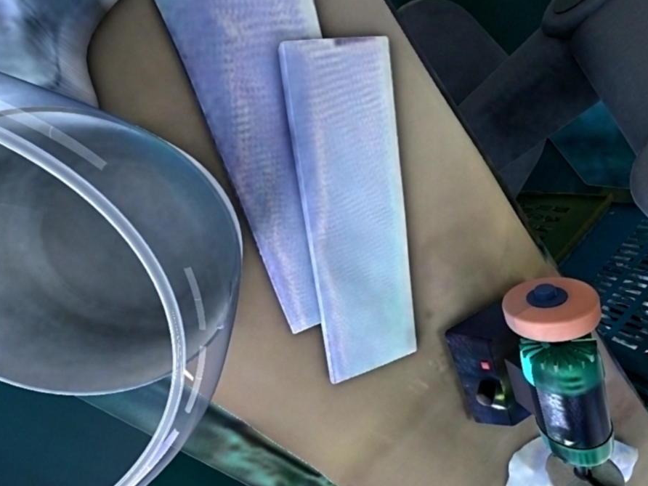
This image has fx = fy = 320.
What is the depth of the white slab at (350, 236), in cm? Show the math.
True span ~ 30.2 cm
Edges: (333, 38), (363, 372)
Span in pixels = sqrt((363 - 333)**2 + (372 - 38)**2) = 335 px
Distance = focal length * true span / span in pixels = 320 * 30.2 / 335 = 28.8 cm
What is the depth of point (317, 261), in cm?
28.6
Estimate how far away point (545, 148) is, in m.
1.237
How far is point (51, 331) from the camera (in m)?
0.232
